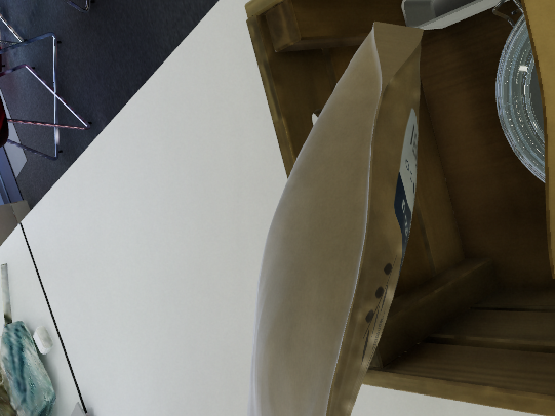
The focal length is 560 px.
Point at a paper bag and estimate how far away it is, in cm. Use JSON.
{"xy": [359, 257], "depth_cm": 13.6}
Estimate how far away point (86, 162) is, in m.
0.858
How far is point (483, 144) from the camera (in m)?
0.363
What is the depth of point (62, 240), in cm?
102.3
